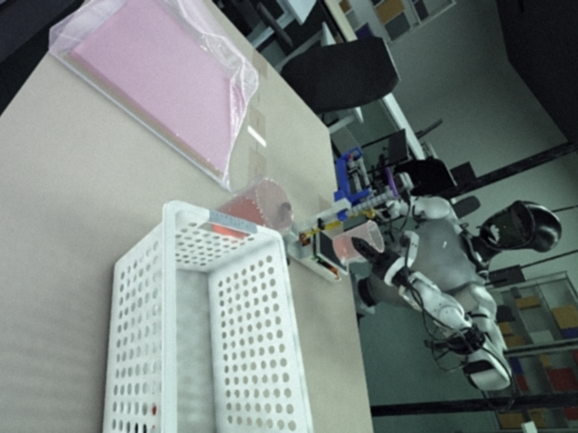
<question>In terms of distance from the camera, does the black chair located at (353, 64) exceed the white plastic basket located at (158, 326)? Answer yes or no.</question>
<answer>yes</answer>
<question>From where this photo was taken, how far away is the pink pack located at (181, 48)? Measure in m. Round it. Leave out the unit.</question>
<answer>0.63</answer>
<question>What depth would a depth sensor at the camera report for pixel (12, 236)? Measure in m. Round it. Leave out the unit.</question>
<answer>0.32</answer>
